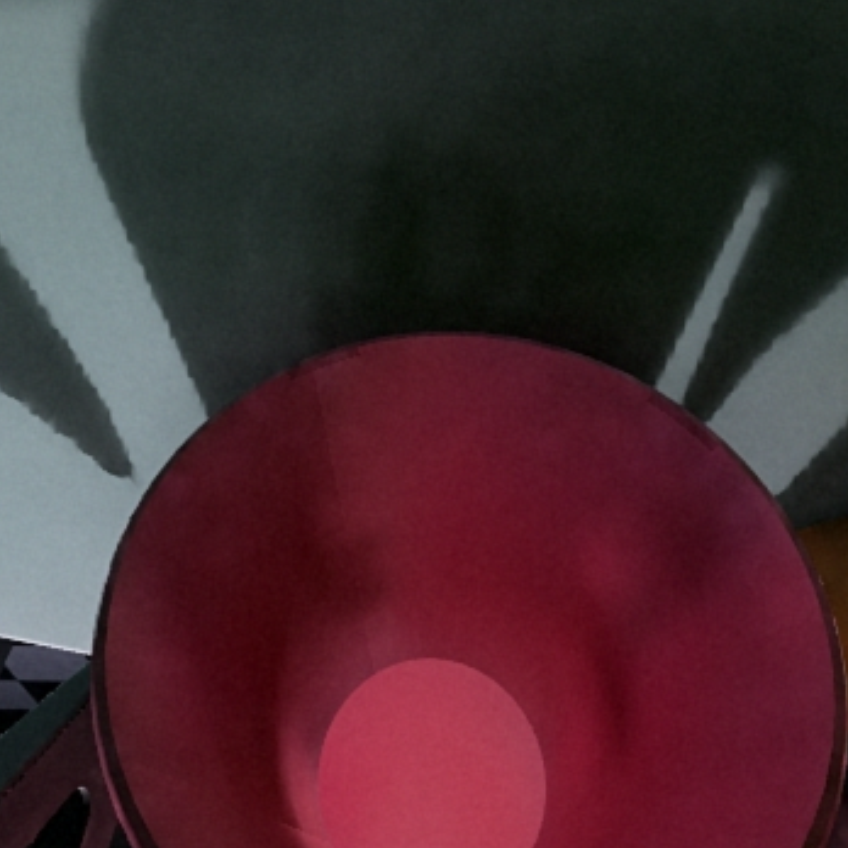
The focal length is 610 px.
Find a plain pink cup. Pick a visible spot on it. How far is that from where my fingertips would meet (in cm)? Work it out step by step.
Where the fingertips would meet: pixel (414, 664), depth: about 10.1 cm
Plain pink cup: pixel (656, 695), depth: about 9.4 cm
Forward = object depth - fingertip depth = 9.4 - 10.1 = -0.7 cm
Right of the fingertips: about 3.7 cm
Down from the fingertips: about 0.3 cm
Distance = sqrt(forward^2 + right^2 + down^2) = sqrt((-0.7)^2 + 3.7^2 + 0.3^2) = 3.8 cm
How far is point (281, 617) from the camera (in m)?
0.111
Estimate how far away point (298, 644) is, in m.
0.121
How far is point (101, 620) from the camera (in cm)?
6.1
